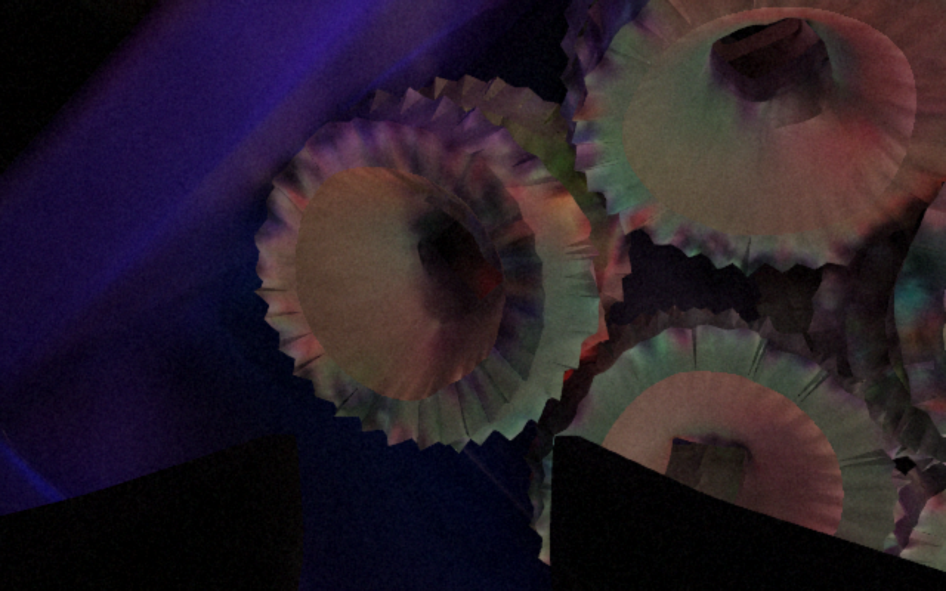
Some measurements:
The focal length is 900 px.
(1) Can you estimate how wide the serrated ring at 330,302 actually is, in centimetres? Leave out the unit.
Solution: 6.1
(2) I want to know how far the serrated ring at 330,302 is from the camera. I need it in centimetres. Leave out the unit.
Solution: 17.3
